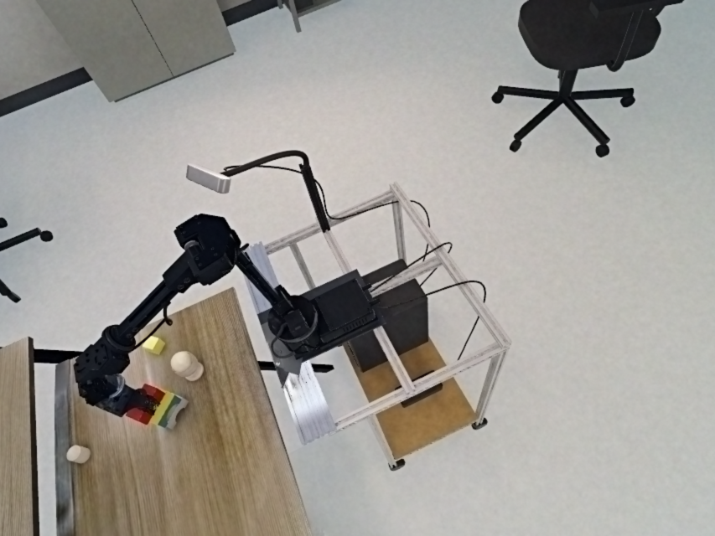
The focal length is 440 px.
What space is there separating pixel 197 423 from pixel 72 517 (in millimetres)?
271

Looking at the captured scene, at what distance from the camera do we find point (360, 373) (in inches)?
56.98

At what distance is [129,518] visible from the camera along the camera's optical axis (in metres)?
0.789

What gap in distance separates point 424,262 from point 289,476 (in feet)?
1.736

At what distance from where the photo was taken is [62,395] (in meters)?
0.939

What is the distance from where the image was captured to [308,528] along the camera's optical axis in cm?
74.2

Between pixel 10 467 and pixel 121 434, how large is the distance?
0.607ft

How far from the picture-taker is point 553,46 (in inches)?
67.98

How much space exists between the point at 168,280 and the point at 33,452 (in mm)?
461

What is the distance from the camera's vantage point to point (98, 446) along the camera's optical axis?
0.870 m

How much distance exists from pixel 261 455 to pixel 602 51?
70.99 inches

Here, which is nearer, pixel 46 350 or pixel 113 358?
pixel 113 358

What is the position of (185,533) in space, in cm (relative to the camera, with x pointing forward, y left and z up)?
(76.4, 30.4, -47.0)

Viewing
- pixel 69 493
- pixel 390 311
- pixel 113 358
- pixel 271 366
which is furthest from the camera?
pixel 271 366

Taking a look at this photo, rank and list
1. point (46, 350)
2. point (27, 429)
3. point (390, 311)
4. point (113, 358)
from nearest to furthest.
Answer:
point (113, 358), point (27, 429), point (46, 350), point (390, 311)

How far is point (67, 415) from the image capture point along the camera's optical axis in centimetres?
91.2

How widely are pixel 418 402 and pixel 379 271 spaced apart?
0.433 metres

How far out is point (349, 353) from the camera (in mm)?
1489

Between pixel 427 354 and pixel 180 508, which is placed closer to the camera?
pixel 180 508

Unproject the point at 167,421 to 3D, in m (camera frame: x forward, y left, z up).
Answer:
(0.848, 0.375, -0.303)

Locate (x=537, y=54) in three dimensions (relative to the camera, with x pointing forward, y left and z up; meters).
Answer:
(1.757, -0.709, 0.843)

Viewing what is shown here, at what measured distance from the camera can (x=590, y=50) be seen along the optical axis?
1.680 metres
